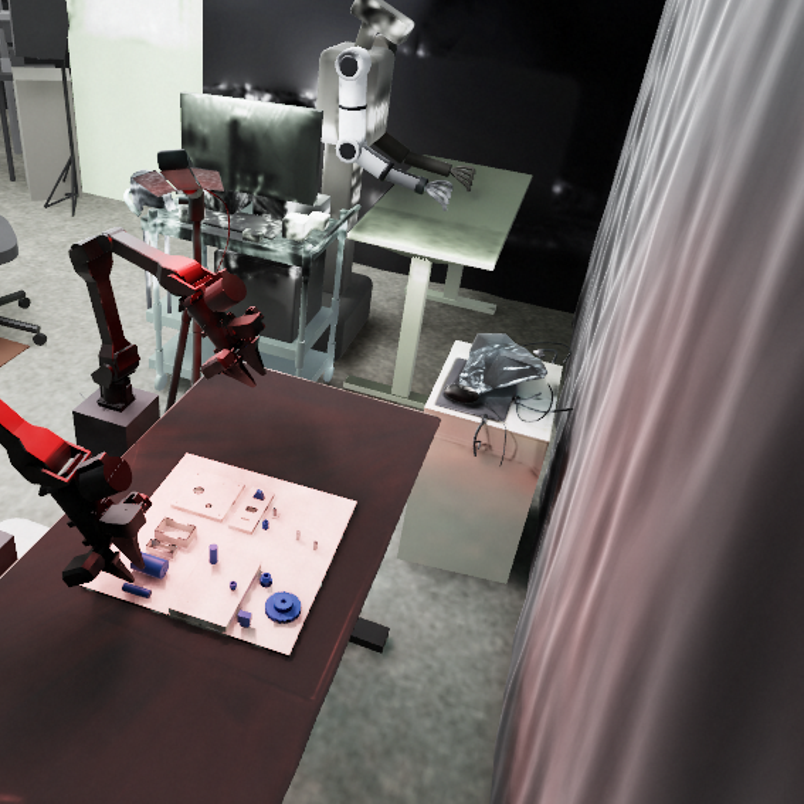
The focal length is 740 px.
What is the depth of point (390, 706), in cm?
195.8
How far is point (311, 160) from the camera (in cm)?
255.9
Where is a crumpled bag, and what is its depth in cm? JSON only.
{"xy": [489, 360], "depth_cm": 223.4}
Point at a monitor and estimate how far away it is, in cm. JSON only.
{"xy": [285, 135], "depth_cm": 254.5}
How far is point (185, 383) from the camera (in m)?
3.134
